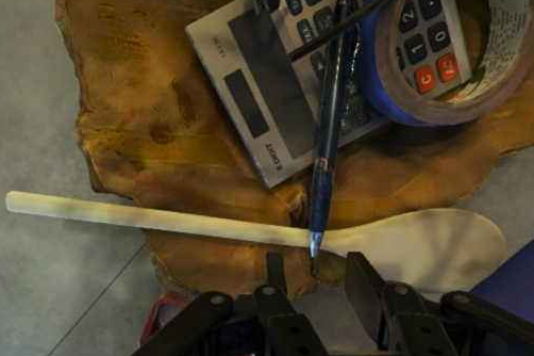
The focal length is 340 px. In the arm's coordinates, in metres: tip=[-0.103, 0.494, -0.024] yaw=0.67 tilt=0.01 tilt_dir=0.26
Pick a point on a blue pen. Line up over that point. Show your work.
Blue pen: at (343, 49)
Spot straight below the gripper: (302, 242)
Gap right in the picture ~ 0.017 m
Gap up in the picture ~ 0.104 m
Picture right, in the arm's axes = (cos(yaw), sin(yaw)) = (cos(0.67), sin(0.67)) = (0.784, 0.621)
Picture up, in the arm's axes = (-sin(yaw), cos(yaw)) = (-0.621, 0.784)
Move = gap right * picture right + gap up * picture up = 0.017 * (0.784, 0.621) + 0.104 * (-0.621, 0.784) = (-0.051, 0.092) m
Target = tip + move = (-0.103, 0.494) + (-0.051, 0.092) = (-0.154, 0.586) m
Distance to move = sqrt((-0.051)**2 + 0.092**2) = 0.105 m
Lined up before the move (within 0.02 m)? 0.105 >= 0.02, so no
